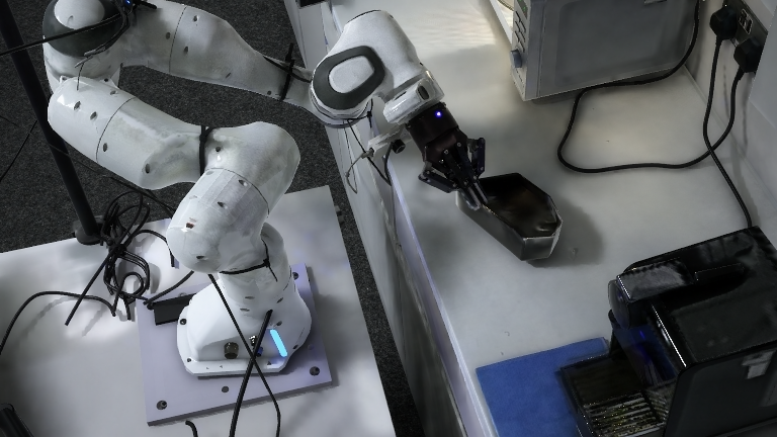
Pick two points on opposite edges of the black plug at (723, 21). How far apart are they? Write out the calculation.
True size ~ 5.1 cm
Edges: (719, 9), (729, 39)
Size in the image = sqrt((729 - 719)**2 + (39 - 9)**2) = 32 px
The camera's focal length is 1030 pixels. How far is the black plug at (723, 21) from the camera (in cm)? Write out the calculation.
Distance from the camera = focal length * true size / size in the image = 1030 * 5.1 / 32 = 164.2 cm
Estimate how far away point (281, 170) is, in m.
1.467
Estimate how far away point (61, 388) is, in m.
1.697
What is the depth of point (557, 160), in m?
1.758
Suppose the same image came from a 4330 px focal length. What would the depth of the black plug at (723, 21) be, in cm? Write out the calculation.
Distance from the camera = focal length * true size / size in the image = 4330 * 5.1 / 32 = 690.1 cm
